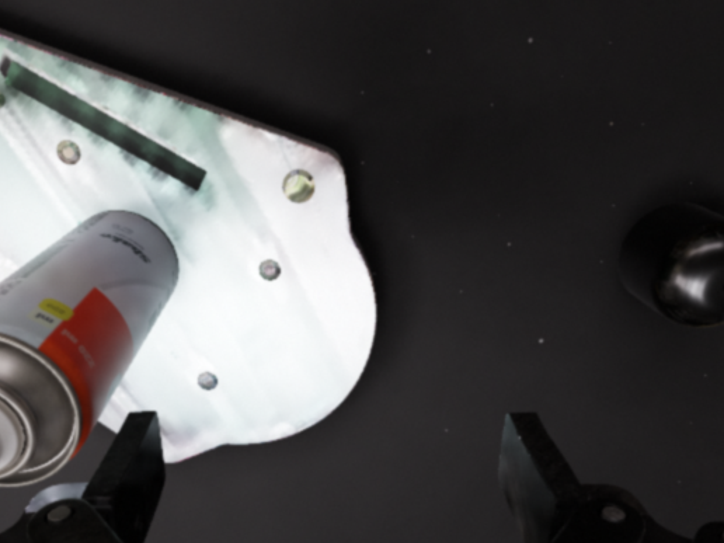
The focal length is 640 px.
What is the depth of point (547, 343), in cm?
35.3
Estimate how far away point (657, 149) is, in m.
0.310
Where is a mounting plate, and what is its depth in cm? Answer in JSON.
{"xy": [235, 180], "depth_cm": 29.3}
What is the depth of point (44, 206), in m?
0.297
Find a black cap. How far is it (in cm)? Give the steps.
Pixel: (700, 256)
Endpoints: (666, 318), (718, 214)
Size in the image = sqrt((718 - 666)^2 + (318 - 214)^2) = 116 px
Physical size: about 5.1 cm
Depth = focal length * physical size / size in the image = 640 * 5.1 / 116 = 28.1 cm
